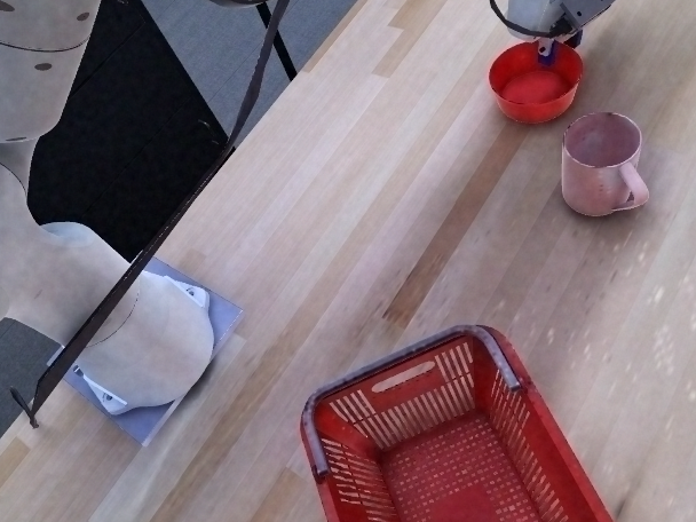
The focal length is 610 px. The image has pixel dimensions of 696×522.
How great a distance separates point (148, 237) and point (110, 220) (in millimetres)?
99

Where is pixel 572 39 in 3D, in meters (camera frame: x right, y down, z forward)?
(0.300, -0.296, 0.814)

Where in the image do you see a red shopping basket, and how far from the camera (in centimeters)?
(583, 503), 45.8 centimeters

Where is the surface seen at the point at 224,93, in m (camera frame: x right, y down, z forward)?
(-0.457, -0.622, 2.246)

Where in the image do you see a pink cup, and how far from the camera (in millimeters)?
(588,147), 721 millimeters

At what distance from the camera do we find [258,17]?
2.429 m

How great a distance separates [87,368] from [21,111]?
357 millimetres

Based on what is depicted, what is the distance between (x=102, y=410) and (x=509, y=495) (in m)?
0.493

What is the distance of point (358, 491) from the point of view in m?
0.554

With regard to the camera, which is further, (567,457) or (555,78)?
(555,78)

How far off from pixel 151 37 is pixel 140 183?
0.839ft

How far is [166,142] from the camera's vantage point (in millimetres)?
1113

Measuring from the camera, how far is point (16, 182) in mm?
495

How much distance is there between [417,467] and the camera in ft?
2.064

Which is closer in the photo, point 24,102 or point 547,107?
point 24,102

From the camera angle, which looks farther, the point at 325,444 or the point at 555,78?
the point at 555,78

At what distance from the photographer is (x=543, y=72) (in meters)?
0.851

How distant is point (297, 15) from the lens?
2368mm

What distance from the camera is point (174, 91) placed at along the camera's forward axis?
3.552 ft
